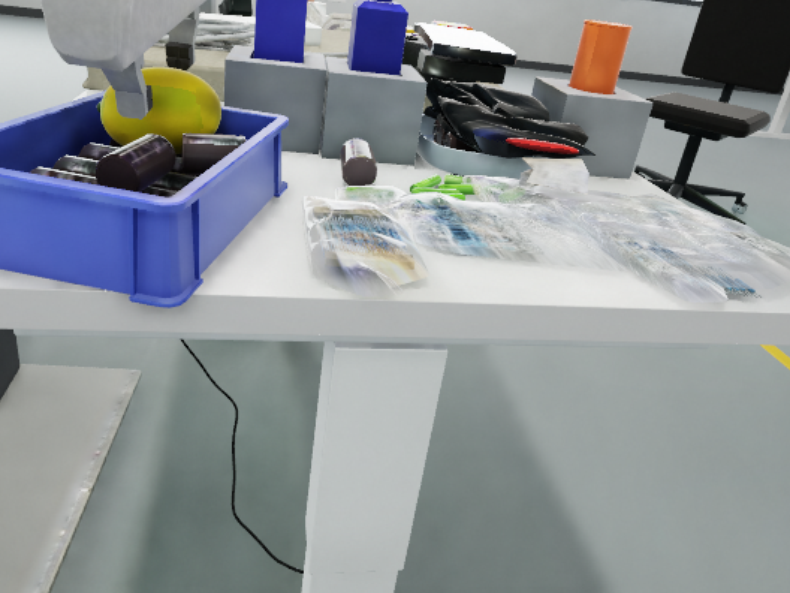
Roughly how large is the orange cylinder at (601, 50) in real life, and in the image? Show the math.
Actual size ≈ 6.7 cm
Endpoints: (591, 92), (608, 22)
Size in pixels = sqrt((608 - 591)^2 + (92 - 22)^2) = 72 px
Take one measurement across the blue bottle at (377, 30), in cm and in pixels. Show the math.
Actual size ≈ 5.1 cm
Endpoints: (350, 27), (405, 33)
Size in pixels = sqrt((405 - 350)^2 + (33 - 27)^2) = 55 px
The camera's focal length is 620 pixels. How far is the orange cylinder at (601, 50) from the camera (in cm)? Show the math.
Depth = focal length * actual size / size in pixels = 620 * 6.7 / 72 = 57.7 cm
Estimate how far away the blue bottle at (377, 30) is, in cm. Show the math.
Depth = focal length * actual size / size in pixels = 620 * 5.1 / 55 = 57.5 cm
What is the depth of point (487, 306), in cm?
36.2
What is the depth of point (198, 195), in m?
0.32
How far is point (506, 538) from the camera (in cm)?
113.1
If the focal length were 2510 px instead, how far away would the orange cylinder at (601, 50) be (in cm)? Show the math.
Depth = focal length * actual size / size in pixels = 2510 * 6.7 / 72 = 233.6 cm
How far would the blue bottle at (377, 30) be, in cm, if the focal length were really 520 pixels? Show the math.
Depth = focal length * actual size / size in pixels = 520 * 5.1 / 55 = 48.2 cm
